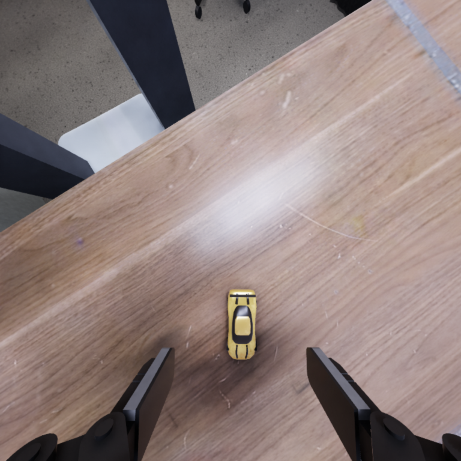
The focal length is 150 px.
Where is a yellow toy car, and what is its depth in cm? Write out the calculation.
Pixel: (244, 299)
Opposite edges: (241, 289), (241, 359)
Size in pixels = 359 - 289 = 70 px
Real size: about 7.3 cm
Depth = focal length * real size / size in pixels = 150 * 7.3 / 70 = 15.6 cm
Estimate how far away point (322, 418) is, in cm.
15.7
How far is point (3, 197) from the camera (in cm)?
83.8
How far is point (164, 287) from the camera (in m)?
0.165
